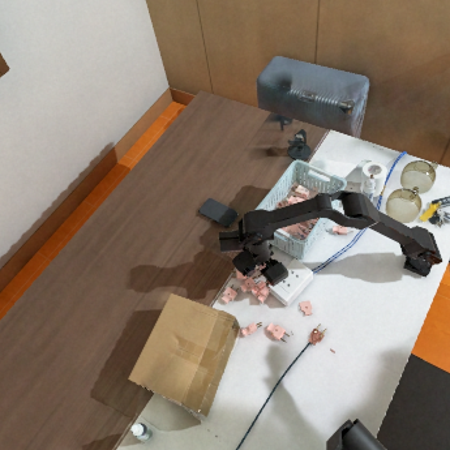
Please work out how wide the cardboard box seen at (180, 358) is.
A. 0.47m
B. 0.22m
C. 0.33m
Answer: B
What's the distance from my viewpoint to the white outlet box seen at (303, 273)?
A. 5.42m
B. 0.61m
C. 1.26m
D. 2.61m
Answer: C
